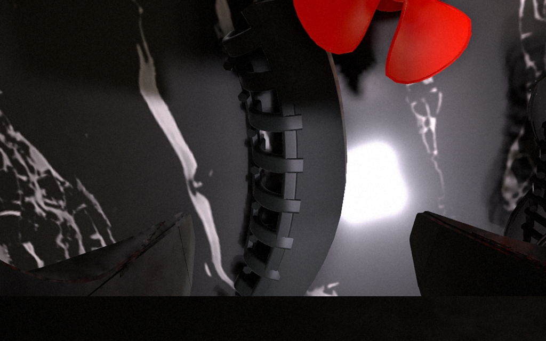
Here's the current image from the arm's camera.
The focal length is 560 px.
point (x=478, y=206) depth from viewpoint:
8 in
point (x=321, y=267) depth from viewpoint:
8 in
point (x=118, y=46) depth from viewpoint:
7 in
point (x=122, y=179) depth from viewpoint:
8 in
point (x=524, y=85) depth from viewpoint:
7 in
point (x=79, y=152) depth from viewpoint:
7 in
